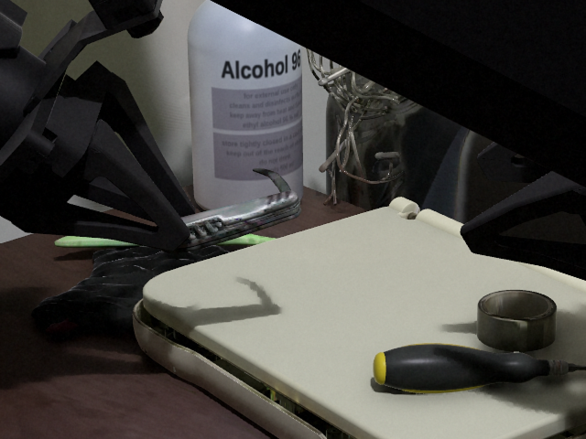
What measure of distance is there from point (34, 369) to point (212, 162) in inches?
9.28

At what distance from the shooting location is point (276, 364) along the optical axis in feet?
2.983

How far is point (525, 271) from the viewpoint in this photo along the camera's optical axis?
3.315ft

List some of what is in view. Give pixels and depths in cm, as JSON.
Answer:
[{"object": "black tape roll", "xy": [533, 315], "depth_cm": 94.4}]

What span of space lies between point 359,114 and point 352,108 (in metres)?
0.021

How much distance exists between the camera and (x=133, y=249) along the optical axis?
1.118 metres

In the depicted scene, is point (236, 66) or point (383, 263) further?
point (236, 66)

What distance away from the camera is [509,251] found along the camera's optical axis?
797 millimetres

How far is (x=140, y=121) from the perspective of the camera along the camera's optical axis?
2.903ft

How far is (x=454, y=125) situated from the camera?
3.750 ft

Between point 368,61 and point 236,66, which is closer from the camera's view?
point 368,61

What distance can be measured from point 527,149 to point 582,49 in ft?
0.118

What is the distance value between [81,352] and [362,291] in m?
0.158

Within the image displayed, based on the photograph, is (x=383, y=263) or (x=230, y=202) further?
(x=230, y=202)

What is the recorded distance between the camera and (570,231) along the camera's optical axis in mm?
1087

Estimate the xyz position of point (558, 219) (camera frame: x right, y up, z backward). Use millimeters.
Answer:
(157, 0, -1092)

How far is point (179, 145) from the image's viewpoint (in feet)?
4.522

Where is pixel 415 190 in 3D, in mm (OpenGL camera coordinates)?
(78, 18, -1175)
